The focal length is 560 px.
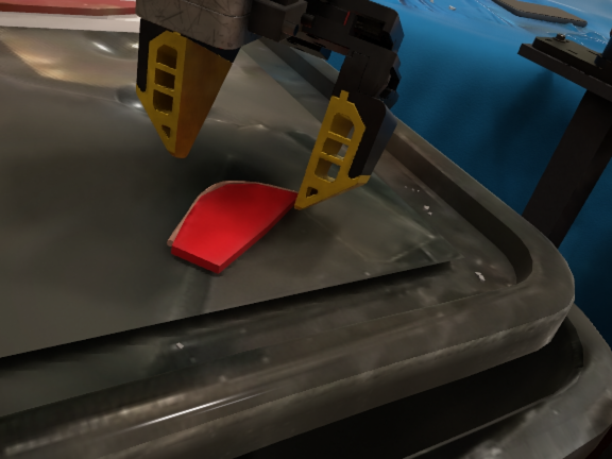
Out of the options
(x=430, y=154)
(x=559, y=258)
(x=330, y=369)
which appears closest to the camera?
(x=330, y=369)

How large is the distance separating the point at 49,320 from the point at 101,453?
6.9cm

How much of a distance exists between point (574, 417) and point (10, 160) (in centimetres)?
32.0

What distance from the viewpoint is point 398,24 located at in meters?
0.251

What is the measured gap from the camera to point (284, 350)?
0.230 metres

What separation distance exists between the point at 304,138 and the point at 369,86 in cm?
17.9

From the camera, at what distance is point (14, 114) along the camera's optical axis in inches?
13.94

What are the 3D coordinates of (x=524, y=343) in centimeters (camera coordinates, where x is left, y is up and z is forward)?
(-11.6, -6.1, 29.5)

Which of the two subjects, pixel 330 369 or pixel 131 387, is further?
pixel 330 369

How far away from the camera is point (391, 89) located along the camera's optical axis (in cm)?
26.5

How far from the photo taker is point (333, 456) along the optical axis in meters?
0.536

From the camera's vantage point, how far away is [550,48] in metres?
0.591

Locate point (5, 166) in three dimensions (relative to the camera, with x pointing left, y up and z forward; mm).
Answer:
(160, 34, 307)

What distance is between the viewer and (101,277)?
25.4 centimetres

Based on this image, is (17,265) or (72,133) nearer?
(17,265)

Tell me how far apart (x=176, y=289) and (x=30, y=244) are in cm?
7.0

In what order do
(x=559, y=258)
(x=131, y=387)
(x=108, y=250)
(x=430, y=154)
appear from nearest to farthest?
1. (x=131, y=387)
2. (x=108, y=250)
3. (x=559, y=258)
4. (x=430, y=154)

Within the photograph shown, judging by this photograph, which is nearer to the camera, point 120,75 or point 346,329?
point 346,329

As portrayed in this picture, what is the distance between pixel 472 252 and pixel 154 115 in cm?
21.0

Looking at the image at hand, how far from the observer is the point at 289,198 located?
329 mm

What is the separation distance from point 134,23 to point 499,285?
393mm

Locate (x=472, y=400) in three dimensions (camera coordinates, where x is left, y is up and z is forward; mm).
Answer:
(-118, -121, 395)

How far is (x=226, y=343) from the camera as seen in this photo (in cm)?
25.2
